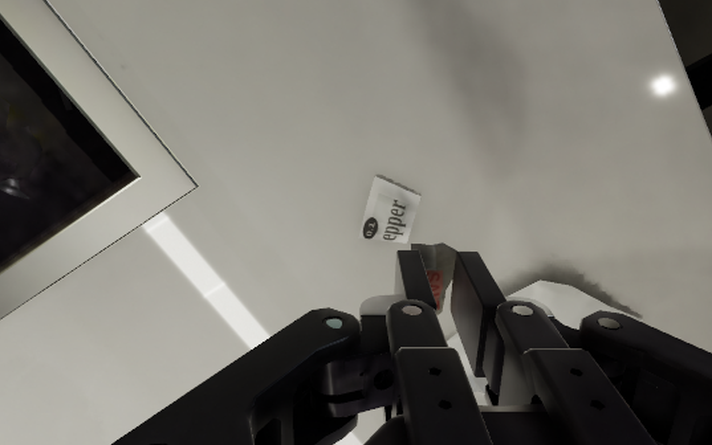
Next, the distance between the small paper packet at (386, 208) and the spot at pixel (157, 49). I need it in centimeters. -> 11.2 cm
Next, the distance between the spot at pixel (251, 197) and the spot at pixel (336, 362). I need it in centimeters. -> 13.3 cm
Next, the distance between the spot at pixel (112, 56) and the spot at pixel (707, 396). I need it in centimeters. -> 21.9 cm
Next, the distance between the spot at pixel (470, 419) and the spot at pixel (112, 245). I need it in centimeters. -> 20.0 cm
